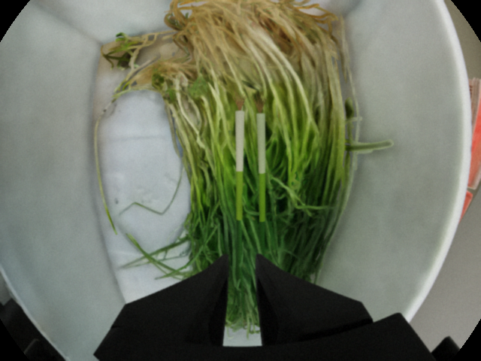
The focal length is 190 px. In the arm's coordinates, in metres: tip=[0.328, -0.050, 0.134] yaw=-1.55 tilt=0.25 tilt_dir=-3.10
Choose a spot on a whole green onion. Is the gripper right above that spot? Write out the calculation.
Whole green onion: pixel (261, 201)
Where the gripper would land: (240, 188)
Gap right in the image ≈ 0.021 m
Gap up in the image ≈ -0.013 m
Image right, in the arm's axes = (cos(yaw), sin(yaw)) = (cos(-1.55), sin(-1.55)) = (0.021, -1.000)
Image up, in the arm's axes = (-sin(yaw), cos(yaw)) = (1.000, 0.021)
Move = gap right * image right + gap up * image up = 0.021 * (0.021, -1.000) + (-0.013) * (1.000, 0.021) = (-0.013, -0.021) m
Target = tip + move = (0.328, -0.050) + (-0.013, -0.021) = (0.315, -0.071) m
Length of the move = sqrt((-0.013)^2 + (-0.021)^2) = 0.025 m
Lined up (within 0.02 m)? 0.025 >= 0.02, so no
